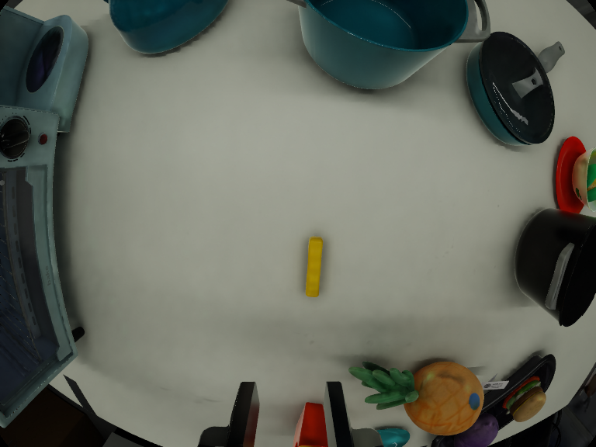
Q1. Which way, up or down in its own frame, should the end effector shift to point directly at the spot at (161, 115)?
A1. up

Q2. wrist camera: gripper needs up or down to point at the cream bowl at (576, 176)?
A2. up

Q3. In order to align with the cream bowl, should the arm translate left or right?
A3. right

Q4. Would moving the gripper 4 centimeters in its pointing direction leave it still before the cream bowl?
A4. yep

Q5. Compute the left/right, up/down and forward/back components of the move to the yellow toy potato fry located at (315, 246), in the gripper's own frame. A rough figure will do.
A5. right 2 centimeters / up 4 centimeters / forward 11 centimeters

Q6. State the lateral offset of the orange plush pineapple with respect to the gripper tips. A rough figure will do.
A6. right 14 centimeters

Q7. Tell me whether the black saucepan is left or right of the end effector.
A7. right

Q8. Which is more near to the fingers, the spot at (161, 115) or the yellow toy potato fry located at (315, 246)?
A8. the yellow toy potato fry located at (315, 246)

